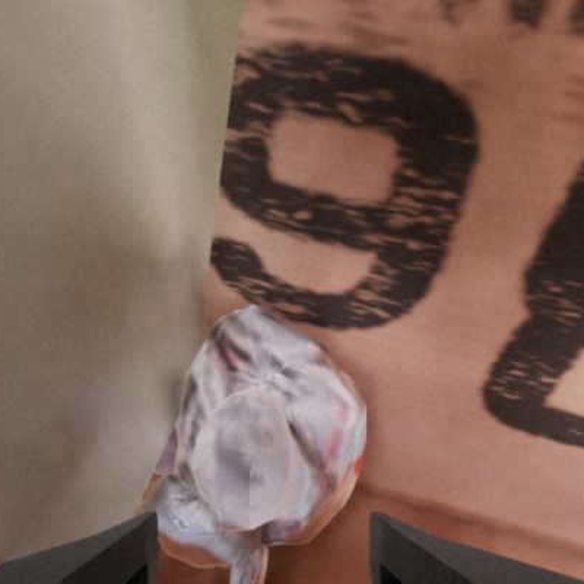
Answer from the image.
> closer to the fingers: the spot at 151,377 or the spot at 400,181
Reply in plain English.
Given the spot at 151,377 and the spot at 400,181, the closer one to the gripper is the spot at 151,377.
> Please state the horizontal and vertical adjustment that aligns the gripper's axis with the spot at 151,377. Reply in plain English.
In the gripper frame, pointing the fingers straight at the spot at 151,377 calls for a shift of 40 mm to the left and 21 mm up.
